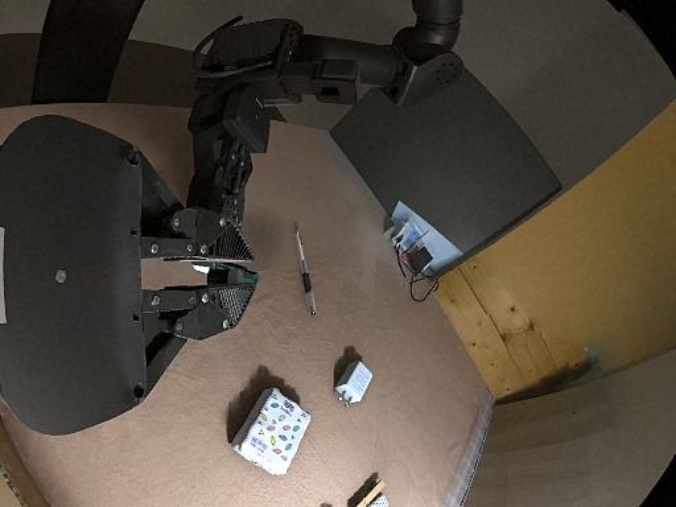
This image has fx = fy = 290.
Is it the point at (x=396, y=353) or the wooden clothes peg @ (x=375, y=487) that's farther from the camera? Answer in JSON.
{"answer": "point at (x=396, y=353)"}
Say the depth of the gel pen @ (x=297, y=230). Measure in centimetres. Answer in JSON.
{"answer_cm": 47.0}
Which object, the point at (x=387, y=458) or the white tissue pack @ (x=273, y=417), has more distance to the camera? Answer in JSON.
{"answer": "point at (x=387, y=458)"}
Tell me the distance from the camera to the white wall charger @ (x=351, y=386). Measure in centimetres. Answer in JSON.
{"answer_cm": 34.7}
Next, the distance between the white tissue pack @ (x=273, y=417) and the point at (x=396, y=353). Measure in centimetres. Answer in JSON.
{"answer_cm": 28.3}
What's the depth of the point at (x=104, y=86) in this frame? Measure in centimetres. Answer in JSON.
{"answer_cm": 32.0}
Give the depth of the point at (x=281, y=312) relative to the camera. Measure in centimetres. Answer in JSON.
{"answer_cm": 37.2}
Checking: how far is the point at (x=144, y=167) from my camera right now? Measure in centimetres. Answer in JSON.
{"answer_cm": 9.4}
